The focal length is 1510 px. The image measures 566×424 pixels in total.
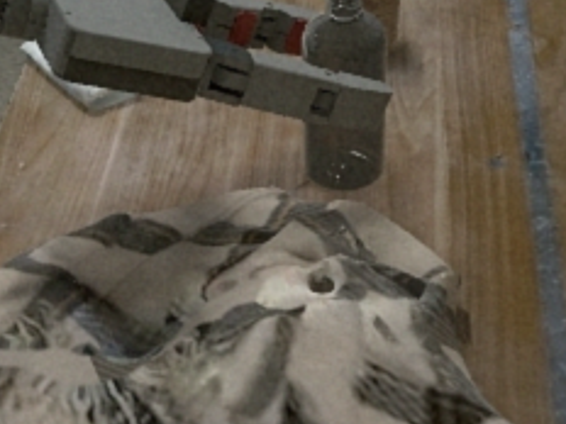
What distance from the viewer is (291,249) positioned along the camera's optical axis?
3.719 feet

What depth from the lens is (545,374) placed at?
1.079 meters

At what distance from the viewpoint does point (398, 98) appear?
1379mm

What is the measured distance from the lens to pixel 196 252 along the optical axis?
1.164 m

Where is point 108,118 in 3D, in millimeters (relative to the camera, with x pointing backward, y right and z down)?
(-1366, -157, -85)

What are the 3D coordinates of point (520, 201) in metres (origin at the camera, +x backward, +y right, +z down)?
(-1.248, 0.194, -0.009)

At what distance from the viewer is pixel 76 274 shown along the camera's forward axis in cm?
115.0

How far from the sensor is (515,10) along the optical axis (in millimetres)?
1503

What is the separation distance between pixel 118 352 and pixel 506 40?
55.8cm

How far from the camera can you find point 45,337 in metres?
1.085

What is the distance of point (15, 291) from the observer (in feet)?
3.716
